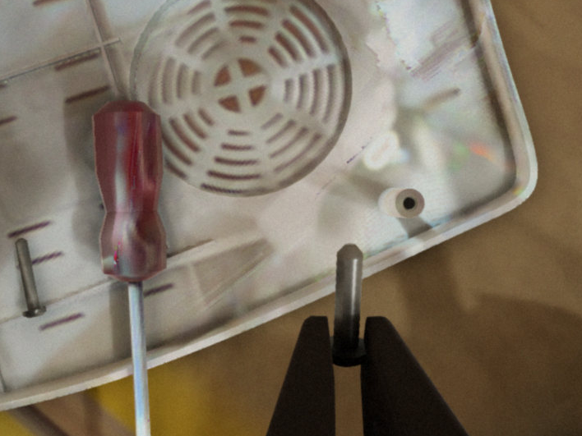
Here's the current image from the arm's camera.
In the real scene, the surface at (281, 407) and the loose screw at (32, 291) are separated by six inches, point to point.
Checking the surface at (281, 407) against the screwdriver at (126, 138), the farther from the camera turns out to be the screwdriver at (126, 138).
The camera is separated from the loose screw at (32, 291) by eight inches.
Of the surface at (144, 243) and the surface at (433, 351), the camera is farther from the surface at (433, 351).
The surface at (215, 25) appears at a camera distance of eight inches.
